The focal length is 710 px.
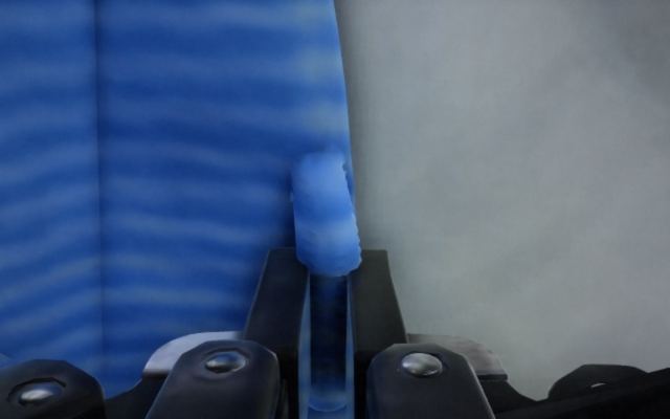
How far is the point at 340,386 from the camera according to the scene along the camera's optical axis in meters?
0.117

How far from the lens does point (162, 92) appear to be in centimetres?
11.2

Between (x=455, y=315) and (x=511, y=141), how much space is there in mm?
35

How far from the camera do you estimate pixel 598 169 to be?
0.419 ft

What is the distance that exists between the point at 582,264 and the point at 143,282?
3.20 inches

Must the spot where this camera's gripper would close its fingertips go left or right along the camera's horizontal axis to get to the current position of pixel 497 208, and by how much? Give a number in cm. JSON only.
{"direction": "right", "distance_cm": 3.1}

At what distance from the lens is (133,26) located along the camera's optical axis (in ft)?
0.354

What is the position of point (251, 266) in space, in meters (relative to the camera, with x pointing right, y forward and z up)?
(-0.015, 0.124, -0.010)

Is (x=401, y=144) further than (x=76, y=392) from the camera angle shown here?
Yes

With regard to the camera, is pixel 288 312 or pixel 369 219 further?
pixel 369 219

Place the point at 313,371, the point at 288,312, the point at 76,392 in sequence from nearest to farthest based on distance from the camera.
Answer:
1. the point at 76,392
2. the point at 288,312
3. the point at 313,371

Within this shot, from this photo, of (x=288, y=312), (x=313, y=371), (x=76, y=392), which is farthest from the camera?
(x=313, y=371)

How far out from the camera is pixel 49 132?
10.9 centimetres

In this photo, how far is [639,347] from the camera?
0.139 metres

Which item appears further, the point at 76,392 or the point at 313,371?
the point at 313,371

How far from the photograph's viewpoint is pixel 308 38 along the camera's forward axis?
4.28 inches

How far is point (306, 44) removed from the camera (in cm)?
10.9

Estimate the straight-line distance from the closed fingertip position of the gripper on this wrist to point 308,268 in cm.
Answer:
1.6

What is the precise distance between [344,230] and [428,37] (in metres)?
0.038

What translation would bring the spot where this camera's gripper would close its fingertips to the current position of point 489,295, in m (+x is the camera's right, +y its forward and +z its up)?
(0.031, 0.013, 0.000)

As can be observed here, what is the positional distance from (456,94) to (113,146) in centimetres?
5.9

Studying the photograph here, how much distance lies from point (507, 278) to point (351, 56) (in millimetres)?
51

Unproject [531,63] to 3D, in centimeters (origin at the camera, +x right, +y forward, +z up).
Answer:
(3.4, 12.2, 2.5)

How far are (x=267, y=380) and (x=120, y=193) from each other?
58 mm

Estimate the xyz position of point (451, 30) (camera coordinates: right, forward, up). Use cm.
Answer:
(2.0, 12.1, 3.1)

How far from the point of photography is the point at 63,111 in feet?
0.358
